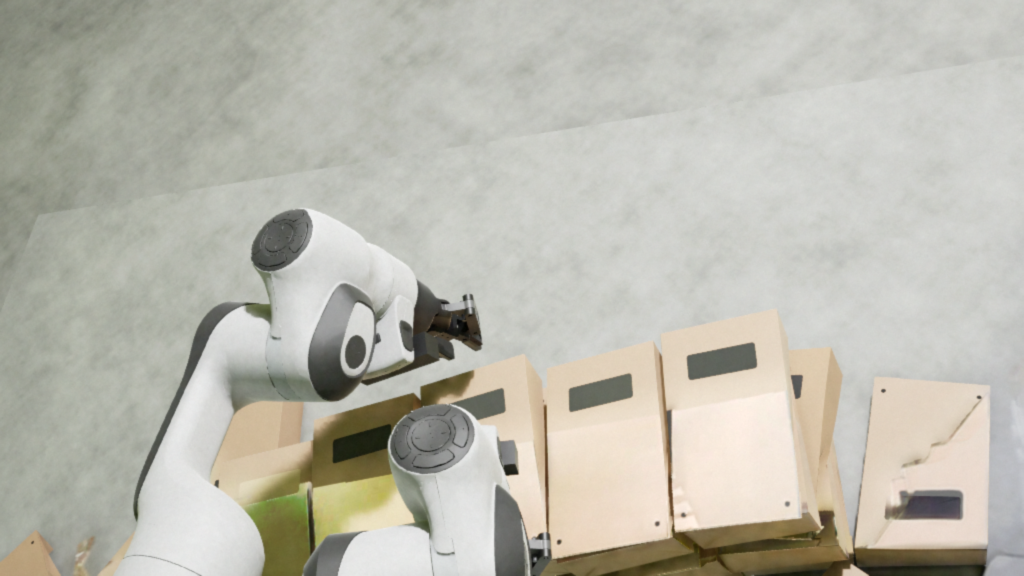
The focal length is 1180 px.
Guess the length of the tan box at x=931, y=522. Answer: Around 0.23 meters.
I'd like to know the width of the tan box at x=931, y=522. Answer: Around 0.14 meters.
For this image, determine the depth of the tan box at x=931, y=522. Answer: Around 1.33 meters.
